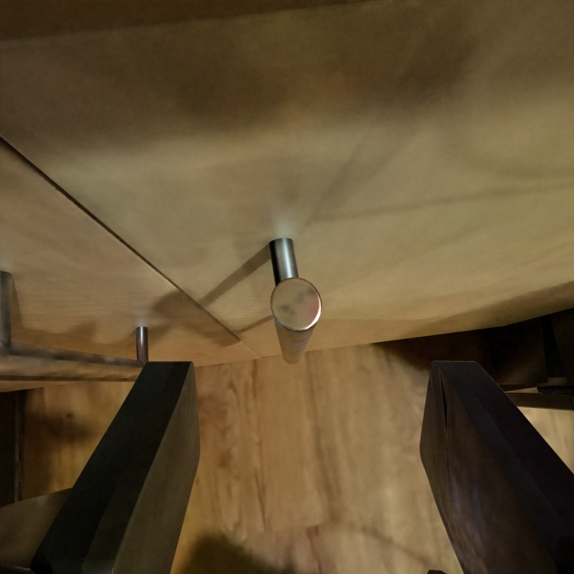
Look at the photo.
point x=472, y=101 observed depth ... 0.072 metres
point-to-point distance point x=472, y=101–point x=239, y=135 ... 0.041 metres
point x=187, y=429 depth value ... 0.065 metres
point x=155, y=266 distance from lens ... 0.140 metres
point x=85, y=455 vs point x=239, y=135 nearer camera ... point x=239, y=135
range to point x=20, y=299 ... 0.161 metres
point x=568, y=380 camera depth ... 0.546 metres
